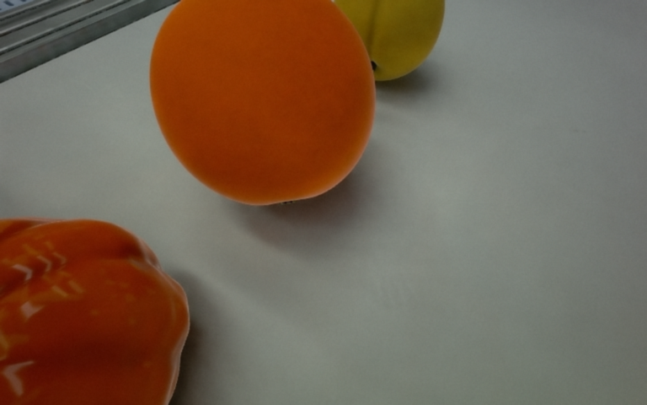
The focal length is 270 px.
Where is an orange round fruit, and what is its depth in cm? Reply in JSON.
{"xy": [257, 102], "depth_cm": 6.4}
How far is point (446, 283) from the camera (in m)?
0.101
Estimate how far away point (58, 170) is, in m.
0.136
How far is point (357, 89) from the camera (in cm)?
7.6
